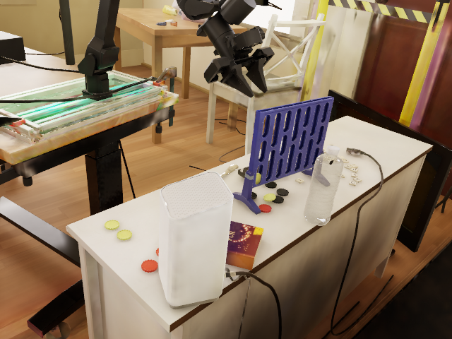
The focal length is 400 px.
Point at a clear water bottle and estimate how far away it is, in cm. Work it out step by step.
Location: (325, 174)
Edges: (310, 185), (336, 192)
Size in pixels = sqrt((336 - 310)**2 + (192 - 185)**2) = 27 px
True size ~ 6.0 cm
Depth = focal length * true size / size in pixels = 400 * 6.0 / 27 = 88.9 cm
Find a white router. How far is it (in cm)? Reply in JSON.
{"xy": [181, 251], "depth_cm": 63.2}
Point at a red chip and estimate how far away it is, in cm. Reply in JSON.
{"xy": [152, 266], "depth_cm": 77.8}
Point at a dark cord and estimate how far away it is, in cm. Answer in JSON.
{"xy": [358, 152], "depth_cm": 131.3}
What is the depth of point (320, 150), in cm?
110.3
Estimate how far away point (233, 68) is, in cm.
87.1
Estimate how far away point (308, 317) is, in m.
1.22
